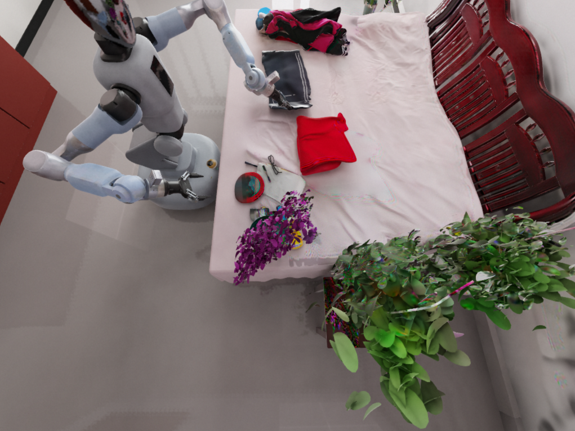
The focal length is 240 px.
[INFO] more remote of the spot at column 247, row 94 and the folded red garment at column 322, row 142: spot at column 247, row 94
[INFO] estimated depth of the green leafy plant at column 475, row 261 (meters): 0.88
[INFO] depth reading for the spot at column 129, row 315 (meters): 1.55
[INFO] depth at the bushy green houseplant at column 409, row 314 (meters): 0.68
[INFO] the spot at column 525, row 108 distance to camera (meters): 1.18
[INFO] the spot at column 229, row 327 range from camera (meters): 1.54
